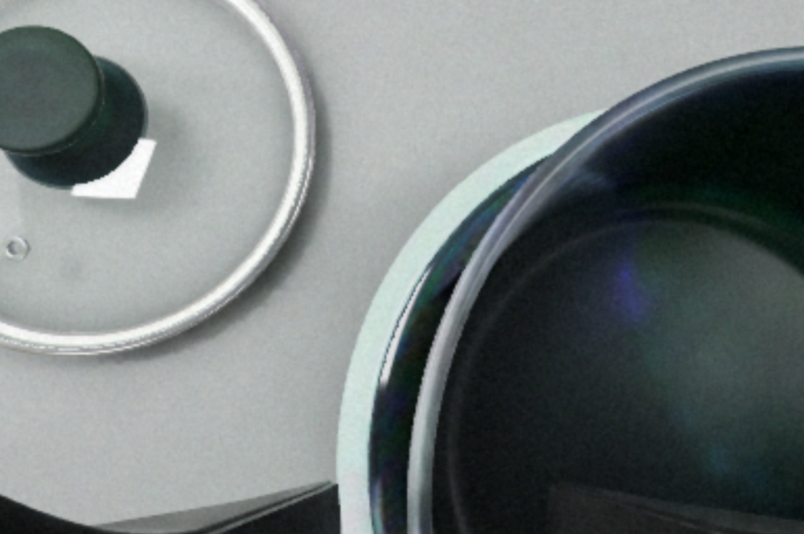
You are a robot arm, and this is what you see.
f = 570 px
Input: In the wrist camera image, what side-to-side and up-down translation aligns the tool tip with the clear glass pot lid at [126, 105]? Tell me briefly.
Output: 128 mm left and 44 mm up, roughly.
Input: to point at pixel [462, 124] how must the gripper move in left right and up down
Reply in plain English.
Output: 16 mm right and 27 mm up to line up with pixel [462, 124].
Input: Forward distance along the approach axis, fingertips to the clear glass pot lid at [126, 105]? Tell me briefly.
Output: The clear glass pot lid at [126, 105]: 165 mm.
